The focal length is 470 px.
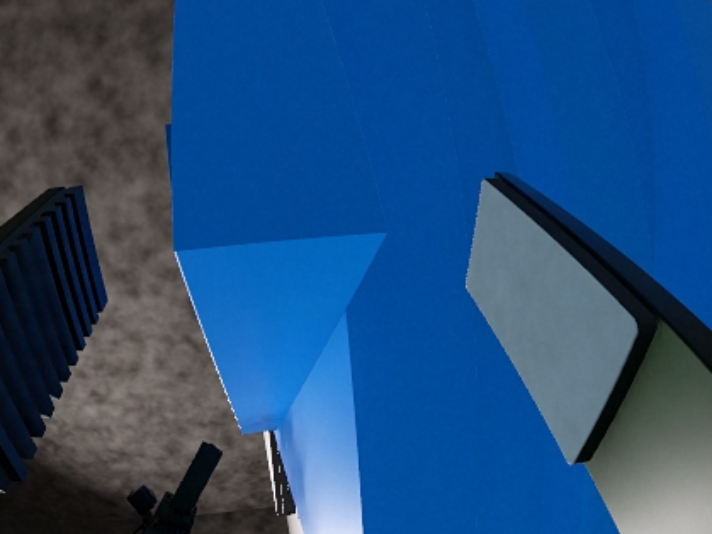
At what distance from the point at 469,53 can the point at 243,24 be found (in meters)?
0.096

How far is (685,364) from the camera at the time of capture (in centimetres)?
3.9

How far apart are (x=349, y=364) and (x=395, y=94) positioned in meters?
0.074

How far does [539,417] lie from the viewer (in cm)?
15.1

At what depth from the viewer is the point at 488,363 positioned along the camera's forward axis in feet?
0.486

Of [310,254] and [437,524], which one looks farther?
[437,524]

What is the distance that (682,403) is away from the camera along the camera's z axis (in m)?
0.039

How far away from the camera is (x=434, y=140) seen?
0.127 metres

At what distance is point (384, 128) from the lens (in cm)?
12.3

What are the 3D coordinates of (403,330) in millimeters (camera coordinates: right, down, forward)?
(13, 16, 122)

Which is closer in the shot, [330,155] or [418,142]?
[330,155]

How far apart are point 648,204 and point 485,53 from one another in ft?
0.300

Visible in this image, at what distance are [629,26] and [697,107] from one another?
46mm

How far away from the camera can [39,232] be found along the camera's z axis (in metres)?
0.056

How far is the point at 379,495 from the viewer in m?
0.118

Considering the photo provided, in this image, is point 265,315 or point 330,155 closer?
point 330,155

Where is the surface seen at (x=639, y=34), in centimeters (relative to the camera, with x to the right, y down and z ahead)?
(12.6, -10.2, 16.5)
